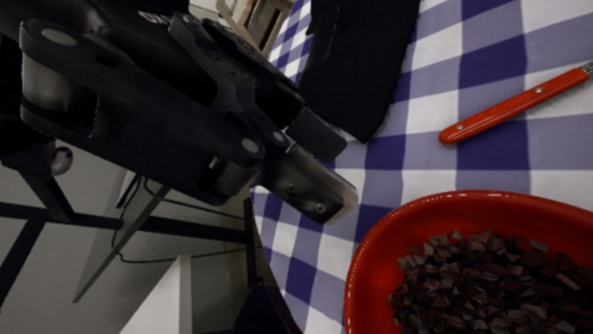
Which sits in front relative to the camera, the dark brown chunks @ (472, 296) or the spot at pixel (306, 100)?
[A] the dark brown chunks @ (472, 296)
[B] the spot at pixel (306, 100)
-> A
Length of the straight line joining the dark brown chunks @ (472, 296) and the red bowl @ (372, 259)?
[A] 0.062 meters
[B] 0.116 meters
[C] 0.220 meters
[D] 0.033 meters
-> A
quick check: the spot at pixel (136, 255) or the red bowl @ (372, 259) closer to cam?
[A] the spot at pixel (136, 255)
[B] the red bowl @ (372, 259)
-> B
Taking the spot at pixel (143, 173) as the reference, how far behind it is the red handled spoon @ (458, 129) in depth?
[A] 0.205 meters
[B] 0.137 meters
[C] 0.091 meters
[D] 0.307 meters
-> B
